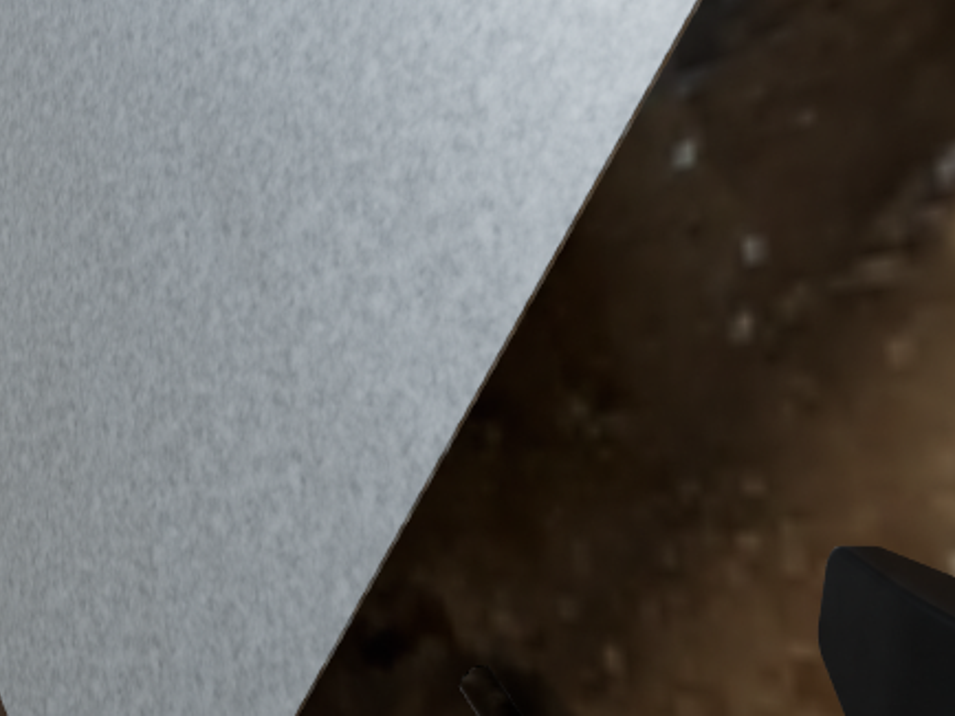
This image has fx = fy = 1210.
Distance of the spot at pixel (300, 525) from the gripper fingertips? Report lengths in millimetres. 114
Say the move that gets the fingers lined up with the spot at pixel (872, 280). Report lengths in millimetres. 81 to the right; 6 up
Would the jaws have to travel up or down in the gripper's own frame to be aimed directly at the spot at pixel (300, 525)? down
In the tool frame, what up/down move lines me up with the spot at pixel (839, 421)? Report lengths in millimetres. 17 down
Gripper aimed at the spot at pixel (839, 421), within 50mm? no
